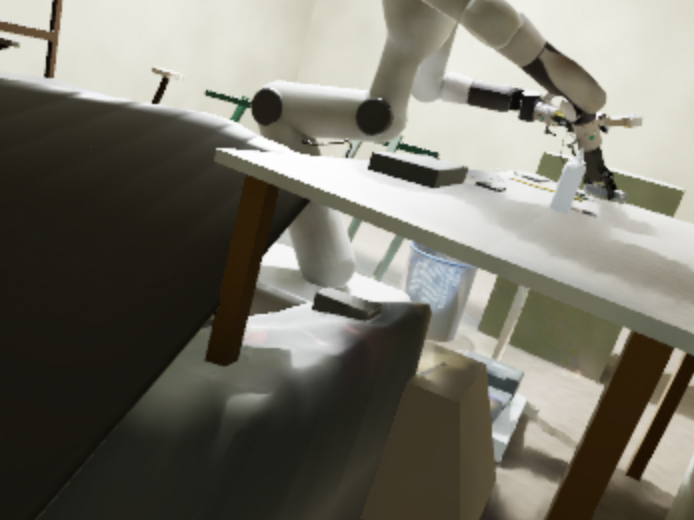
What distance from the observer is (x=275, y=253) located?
2.205 m

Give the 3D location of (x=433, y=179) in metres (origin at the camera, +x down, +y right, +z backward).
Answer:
(-0.143, 0.151, -1.180)

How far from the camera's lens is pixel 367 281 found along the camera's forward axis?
2185mm

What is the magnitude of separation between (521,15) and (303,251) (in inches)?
33.98

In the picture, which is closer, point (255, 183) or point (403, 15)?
point (255, 183)

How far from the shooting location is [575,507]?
738mm

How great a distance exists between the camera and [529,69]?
1573 mm

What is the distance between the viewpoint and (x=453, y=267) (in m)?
2.512

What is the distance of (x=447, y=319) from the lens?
2.599 m

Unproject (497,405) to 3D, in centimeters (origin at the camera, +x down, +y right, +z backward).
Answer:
(43.9, 44.9, -197.5)

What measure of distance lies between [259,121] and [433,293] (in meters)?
0.997

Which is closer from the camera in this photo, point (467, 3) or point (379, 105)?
point (467, 3)

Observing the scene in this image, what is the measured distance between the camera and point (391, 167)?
1189 mm

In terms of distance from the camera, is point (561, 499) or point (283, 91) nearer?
point (561, 499)

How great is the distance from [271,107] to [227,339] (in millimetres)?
1106

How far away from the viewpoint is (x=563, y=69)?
1.564 m

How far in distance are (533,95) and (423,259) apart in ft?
2.440
